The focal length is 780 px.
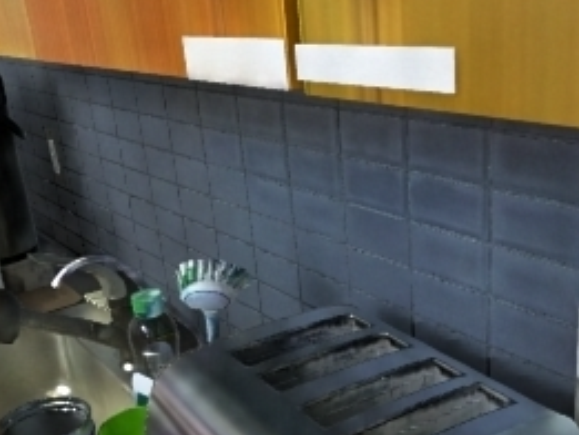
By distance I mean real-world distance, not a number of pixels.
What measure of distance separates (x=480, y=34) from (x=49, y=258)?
89.3 centimetres

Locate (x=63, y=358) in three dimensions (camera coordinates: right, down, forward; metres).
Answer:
(-0.380, 0.239, 1.297)

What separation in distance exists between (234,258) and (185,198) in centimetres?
13.8

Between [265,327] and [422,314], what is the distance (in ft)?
0.50

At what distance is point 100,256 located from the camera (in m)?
0.89

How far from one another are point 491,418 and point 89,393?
0.85 m

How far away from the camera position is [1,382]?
127.5cm

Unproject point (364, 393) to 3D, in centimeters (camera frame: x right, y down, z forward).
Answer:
(5.9, 13.9, 60.0)

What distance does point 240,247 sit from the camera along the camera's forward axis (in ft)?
3.36

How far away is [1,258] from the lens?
144.2 centimetres

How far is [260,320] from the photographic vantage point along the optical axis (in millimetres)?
1027

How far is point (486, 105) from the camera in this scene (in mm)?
219

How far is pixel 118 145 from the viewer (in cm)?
129.2

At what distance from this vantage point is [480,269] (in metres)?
0.66

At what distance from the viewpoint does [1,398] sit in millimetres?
1279

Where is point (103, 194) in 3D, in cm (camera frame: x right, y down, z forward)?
(-33.3, -3.7, 141.6)
